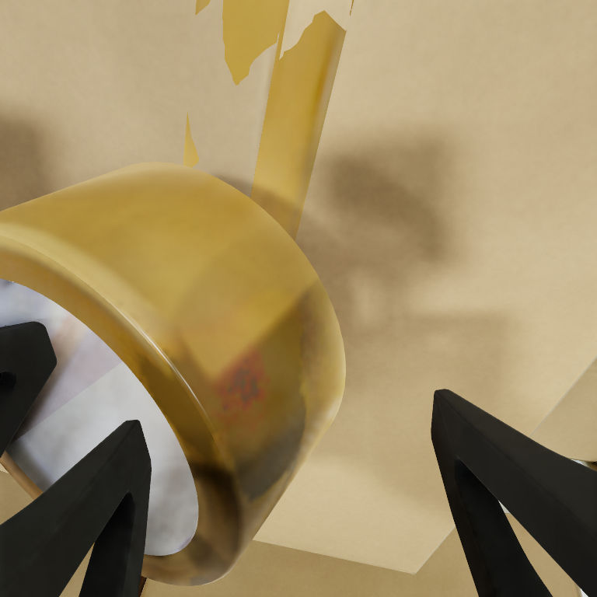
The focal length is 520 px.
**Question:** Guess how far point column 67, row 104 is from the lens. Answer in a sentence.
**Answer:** Looking through the camera, point column 67, row 104 is about 17.4 centimetres away.

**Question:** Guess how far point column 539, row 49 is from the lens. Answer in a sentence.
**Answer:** Looking through the camera, point column 539, row 49 is about 14.5 centimetres away.

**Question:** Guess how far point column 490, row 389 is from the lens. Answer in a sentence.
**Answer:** Looking through the camera, point column 490, row 389 is about 22.9 centimetres away.

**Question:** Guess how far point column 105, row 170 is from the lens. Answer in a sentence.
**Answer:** Looking through the camera, point column 105, row 170 is about 18.7 centimetres away.

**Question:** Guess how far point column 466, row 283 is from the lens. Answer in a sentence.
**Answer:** Looking through the camera, point column 466, row 283 is about 19.6 centimetres away.

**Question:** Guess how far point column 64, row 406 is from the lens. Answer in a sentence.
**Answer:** Looking through the camera, point column 64, row 406 is about 15.3 centimetres away.

